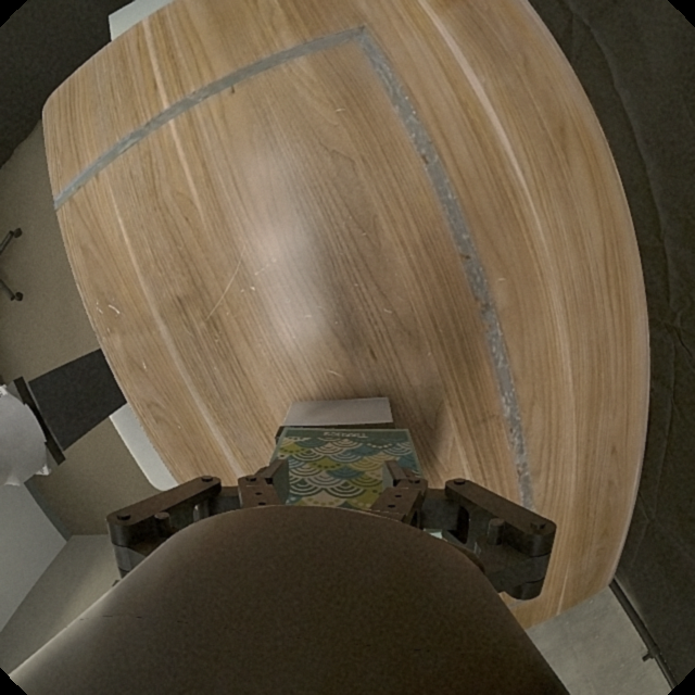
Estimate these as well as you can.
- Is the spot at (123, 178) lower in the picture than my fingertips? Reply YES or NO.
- NO
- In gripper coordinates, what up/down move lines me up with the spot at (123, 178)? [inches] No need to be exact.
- up by 11 inches
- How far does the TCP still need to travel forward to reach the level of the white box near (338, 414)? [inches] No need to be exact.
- 6 inches
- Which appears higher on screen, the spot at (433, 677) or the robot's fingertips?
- the robot's fingertips
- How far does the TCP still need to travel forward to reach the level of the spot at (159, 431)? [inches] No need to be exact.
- 9 inches
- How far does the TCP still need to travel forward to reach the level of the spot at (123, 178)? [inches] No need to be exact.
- 4 inches
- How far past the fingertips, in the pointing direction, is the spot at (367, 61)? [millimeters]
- 65 millimeters
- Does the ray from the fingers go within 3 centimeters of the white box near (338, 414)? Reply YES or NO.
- YES
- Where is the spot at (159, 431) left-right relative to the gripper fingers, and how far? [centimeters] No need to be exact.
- left by 25 centimeters
